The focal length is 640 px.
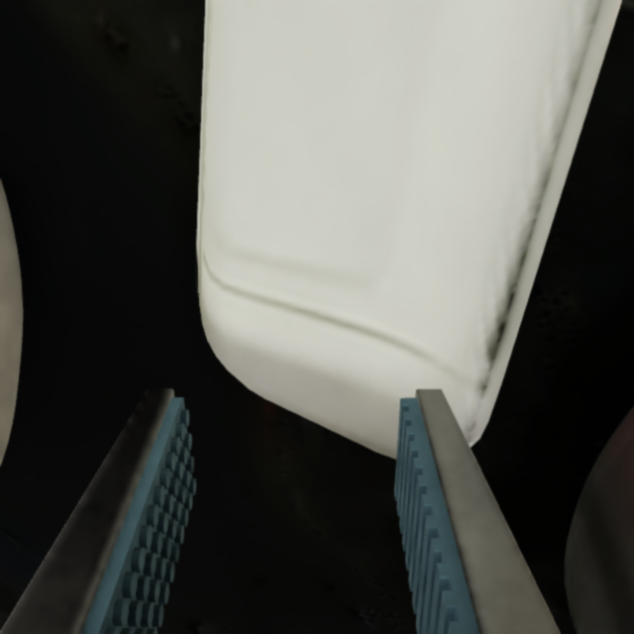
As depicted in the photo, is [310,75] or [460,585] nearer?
[460,585]

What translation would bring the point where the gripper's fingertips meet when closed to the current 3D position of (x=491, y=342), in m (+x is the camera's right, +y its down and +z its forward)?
(0.042, -0.019, 0.018)

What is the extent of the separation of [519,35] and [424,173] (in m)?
0.031

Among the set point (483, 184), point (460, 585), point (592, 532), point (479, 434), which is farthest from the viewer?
point (592, 532)

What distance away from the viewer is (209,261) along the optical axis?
6.91 inches

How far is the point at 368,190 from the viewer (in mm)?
139

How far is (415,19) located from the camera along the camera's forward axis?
0.119m

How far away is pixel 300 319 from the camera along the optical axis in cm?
16.3

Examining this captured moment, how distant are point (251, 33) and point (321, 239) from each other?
4.8cm

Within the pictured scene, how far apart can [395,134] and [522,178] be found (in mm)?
28

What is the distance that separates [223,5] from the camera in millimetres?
143

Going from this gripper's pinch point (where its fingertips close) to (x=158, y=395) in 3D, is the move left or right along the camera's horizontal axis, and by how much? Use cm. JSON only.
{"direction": "left", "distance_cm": 2.4}

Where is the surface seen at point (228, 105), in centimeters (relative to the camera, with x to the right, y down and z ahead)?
(-2.1, -5.0, 15.1)

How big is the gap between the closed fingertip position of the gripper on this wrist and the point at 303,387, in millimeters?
52

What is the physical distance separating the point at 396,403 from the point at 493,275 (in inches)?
1.69

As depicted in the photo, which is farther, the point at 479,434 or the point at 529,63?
the point at 479,434

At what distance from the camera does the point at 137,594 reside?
0.085 meters

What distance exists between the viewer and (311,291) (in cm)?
15.8

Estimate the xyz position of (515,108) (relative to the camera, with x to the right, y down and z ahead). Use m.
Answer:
(0.036, -0.038, 0.115)

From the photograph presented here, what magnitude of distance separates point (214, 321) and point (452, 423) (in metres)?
0.093

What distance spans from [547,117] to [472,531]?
0.074m

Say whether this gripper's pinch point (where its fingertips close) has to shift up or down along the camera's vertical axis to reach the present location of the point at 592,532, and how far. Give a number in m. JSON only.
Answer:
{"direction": "down", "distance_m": 0.045}

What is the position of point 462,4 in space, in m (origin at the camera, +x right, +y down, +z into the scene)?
(0.026, -0.056, 0.114)

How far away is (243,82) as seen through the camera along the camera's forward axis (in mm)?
146

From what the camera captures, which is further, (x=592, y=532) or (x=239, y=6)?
(x=592, y=532)

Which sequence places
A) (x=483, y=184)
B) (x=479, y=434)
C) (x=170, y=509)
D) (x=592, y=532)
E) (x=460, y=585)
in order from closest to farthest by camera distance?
(x=460, y=585) → (x=170, y=509) → (x=483, y=184) → (x=479, y=434) → (x=592, y=532)

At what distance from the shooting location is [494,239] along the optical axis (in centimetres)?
12.7
